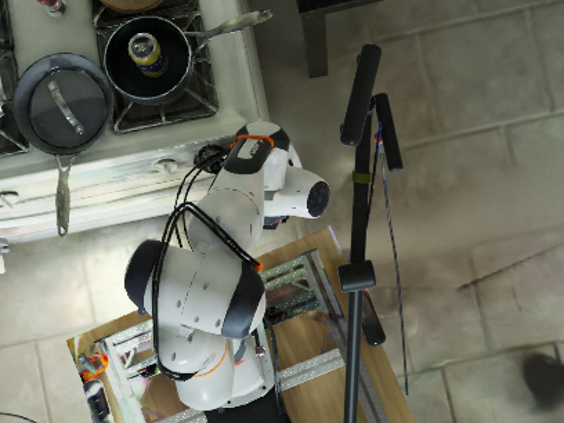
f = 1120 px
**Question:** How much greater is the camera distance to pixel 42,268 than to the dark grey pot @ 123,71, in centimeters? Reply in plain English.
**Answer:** I'd say 93 cm.

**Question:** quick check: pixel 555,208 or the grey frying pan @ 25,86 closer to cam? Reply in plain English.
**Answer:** The grey frying pan @ 25,86 is closer to the camera.

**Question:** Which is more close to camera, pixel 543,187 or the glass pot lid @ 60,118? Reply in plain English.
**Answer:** The glass pot lid @ 60,118 is nearer the lens.

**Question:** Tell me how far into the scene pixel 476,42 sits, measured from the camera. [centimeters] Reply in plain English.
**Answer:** 315 cm.

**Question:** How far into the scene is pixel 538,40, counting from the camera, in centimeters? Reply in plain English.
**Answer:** Its depth is about 314 cm.

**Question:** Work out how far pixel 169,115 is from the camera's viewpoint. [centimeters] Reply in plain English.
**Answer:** Close to 226 cm.

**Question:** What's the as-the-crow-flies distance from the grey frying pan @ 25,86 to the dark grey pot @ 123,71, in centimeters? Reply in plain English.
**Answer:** Estimated: 21 cm.

